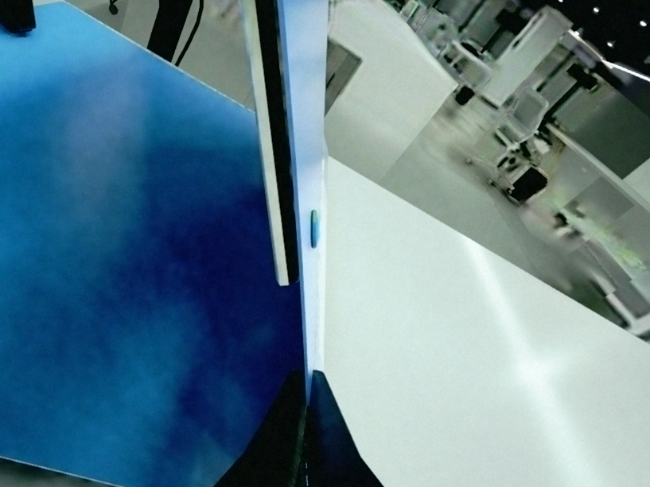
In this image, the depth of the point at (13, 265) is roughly 5 in.
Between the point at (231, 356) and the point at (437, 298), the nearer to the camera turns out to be the point at (231, 356).
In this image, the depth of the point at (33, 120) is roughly 7 in.
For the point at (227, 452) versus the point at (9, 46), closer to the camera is the point at (227, 452).
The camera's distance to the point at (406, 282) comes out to 12 in.
